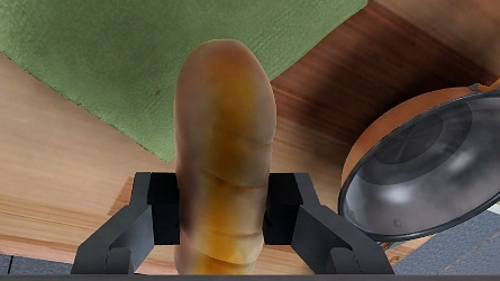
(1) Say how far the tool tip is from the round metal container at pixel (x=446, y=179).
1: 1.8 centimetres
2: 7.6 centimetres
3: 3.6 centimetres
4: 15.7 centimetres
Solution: 4
